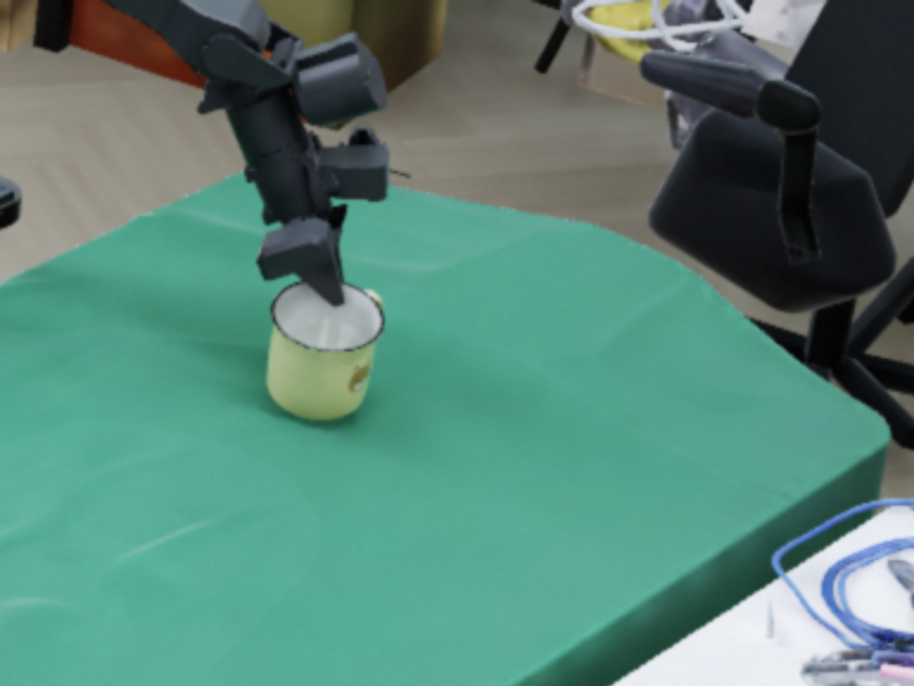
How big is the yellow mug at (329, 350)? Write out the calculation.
Real span ≈ 8.8 cm
Endpoints: (270, 347), (374, 354)
Apparent span = √((374 − 270)² + (354 − 347)²) = 104 px
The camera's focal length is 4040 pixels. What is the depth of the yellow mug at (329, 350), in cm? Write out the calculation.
Distance from the camera = focal length × real span ÷ apparent span = 4040 × 8.8 ÷ 104 = 341.8 cm
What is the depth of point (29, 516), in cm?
324.0
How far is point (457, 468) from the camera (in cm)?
337.7
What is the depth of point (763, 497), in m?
3.38
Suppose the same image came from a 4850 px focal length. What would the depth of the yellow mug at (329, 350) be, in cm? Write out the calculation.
Distance from the camera = focal length × real span ÷ apparent span = 4850 × 8.8 ÷ 104 = 410.4 cm
